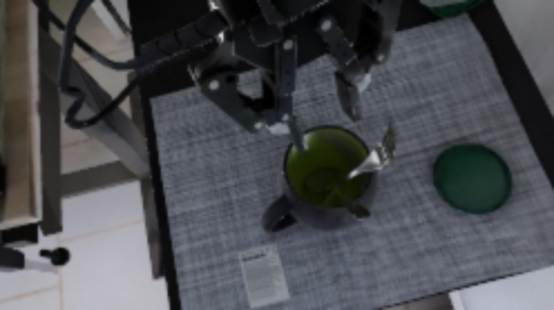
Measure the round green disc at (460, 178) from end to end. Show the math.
Real span ~ 8.8 cm
Opposite edges: (433, 178), (510, 178)
Apparent span = 510 - 433 = 77 px
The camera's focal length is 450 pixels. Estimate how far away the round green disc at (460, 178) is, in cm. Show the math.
Distance from the camera = focal length * real span / apparent span = 450 * 8.8 / 77 = 51.4 cm
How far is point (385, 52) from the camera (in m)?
0.299
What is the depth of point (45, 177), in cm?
68.0
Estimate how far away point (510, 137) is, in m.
0.543
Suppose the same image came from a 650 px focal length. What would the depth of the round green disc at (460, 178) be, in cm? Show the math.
Distance from the camera = focal length * real span / apparent span = 650 * 8.8 / 77 = 74.3 cm
